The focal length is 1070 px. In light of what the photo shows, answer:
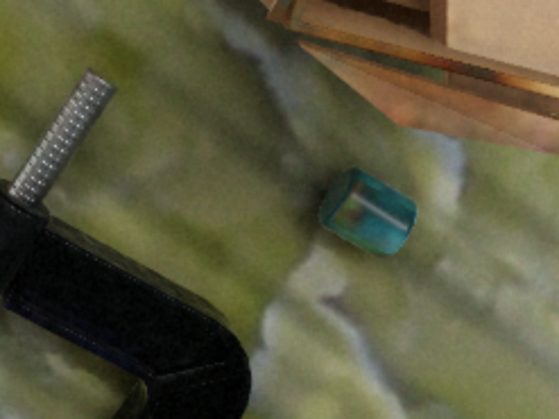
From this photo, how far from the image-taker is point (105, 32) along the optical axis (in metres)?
0.381

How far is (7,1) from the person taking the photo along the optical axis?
374 mm

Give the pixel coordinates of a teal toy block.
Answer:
(379, 229)

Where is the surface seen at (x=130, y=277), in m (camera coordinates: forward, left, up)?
(0.371, 0.052, -0.024)

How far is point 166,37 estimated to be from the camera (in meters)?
0.385

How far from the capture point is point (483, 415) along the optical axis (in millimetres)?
444

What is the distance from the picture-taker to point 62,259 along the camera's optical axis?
14.34 inches

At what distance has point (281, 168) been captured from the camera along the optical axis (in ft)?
1.326

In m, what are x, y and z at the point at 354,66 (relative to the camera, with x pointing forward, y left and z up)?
(0.259, -0.017, 0.034)

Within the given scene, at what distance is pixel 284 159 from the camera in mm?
403

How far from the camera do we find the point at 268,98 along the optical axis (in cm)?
39.6
